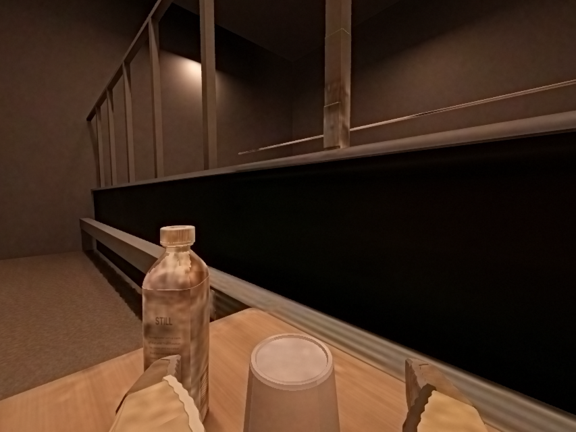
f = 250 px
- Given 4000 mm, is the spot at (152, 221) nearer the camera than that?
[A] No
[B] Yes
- [B]
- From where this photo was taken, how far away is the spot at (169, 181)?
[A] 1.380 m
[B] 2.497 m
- [A]
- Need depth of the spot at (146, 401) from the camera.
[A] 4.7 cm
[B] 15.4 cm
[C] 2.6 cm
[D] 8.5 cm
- [D]
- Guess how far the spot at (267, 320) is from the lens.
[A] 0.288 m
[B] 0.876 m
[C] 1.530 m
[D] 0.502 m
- [D]
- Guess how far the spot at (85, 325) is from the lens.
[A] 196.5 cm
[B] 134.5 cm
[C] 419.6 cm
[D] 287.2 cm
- [B]
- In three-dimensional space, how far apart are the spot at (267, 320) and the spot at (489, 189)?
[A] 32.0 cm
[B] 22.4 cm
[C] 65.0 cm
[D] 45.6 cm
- [D]
